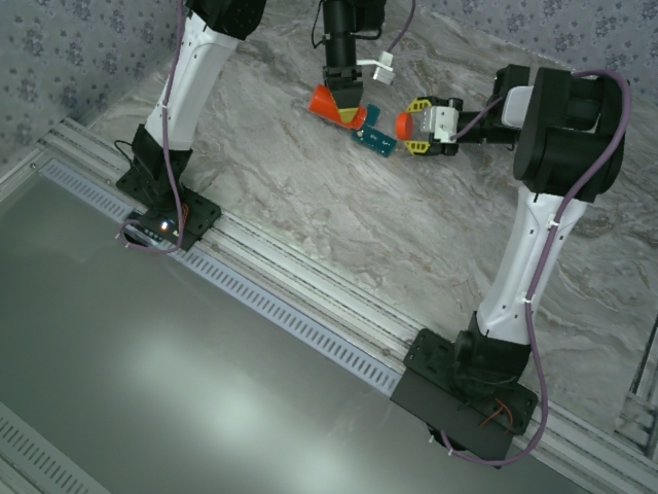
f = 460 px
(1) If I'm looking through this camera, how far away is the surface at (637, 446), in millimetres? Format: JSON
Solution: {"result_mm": 703}
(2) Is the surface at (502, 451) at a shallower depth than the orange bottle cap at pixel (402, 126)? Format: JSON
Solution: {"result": true}
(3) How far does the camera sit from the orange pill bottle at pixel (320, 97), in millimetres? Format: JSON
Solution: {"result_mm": 832}
